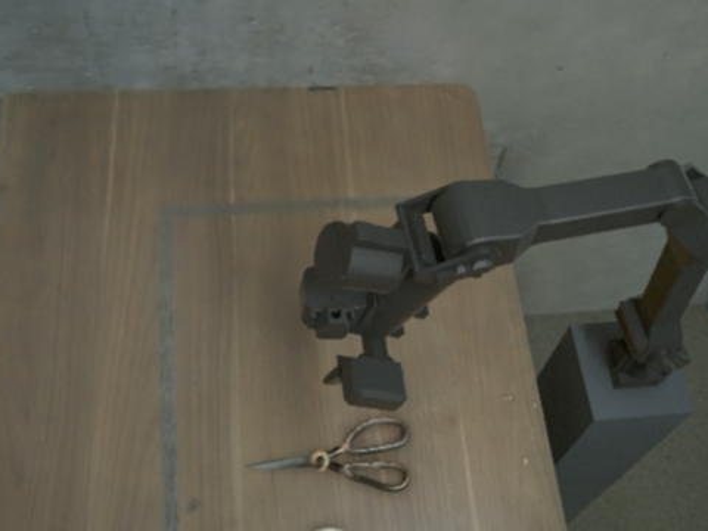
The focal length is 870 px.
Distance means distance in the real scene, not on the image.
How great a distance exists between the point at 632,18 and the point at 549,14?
13.5 centimetres

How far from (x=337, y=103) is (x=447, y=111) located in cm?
17.5

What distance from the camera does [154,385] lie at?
43.80 inches

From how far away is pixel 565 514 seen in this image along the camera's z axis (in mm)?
1591

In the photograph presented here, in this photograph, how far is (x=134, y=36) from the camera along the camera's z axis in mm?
1260

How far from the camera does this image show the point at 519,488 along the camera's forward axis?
107.4cm

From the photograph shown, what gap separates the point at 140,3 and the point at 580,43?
66.6 centimetres

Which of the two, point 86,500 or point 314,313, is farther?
point 86,500

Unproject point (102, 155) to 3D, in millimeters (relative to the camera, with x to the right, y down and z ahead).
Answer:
(-366, -160, 1285)

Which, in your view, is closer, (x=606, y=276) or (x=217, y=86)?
(x=217, y=86)

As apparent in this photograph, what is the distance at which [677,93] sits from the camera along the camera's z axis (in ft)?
4.876

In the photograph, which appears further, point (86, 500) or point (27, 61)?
point (27, 61)

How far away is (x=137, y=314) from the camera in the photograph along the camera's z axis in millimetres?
1160

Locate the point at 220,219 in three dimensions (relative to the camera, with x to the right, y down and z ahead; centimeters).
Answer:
(-18.9, -6.6, 124.3)

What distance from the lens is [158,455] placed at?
1.068 meters

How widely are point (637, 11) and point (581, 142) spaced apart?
0.317 meters

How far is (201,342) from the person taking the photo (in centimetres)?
114.6

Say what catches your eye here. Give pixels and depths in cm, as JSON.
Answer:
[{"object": "scissors", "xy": [319, 462], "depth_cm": 106.5}]
